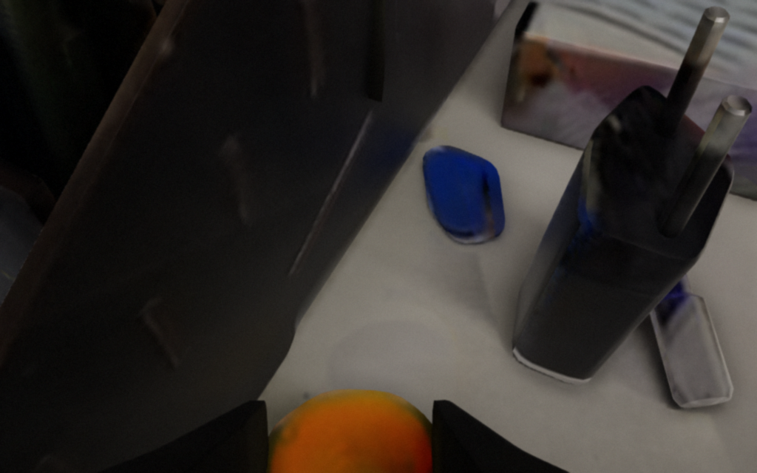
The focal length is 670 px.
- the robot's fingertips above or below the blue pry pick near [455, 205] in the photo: below
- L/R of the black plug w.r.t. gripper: right
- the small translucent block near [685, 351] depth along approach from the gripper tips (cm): 3.4
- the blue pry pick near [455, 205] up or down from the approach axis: up
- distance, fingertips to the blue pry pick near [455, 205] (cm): 8.8
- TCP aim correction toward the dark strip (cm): 0.5 right, 5.5 up
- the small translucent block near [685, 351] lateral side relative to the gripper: right
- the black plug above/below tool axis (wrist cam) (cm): 4.1 up
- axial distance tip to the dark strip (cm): 4.3
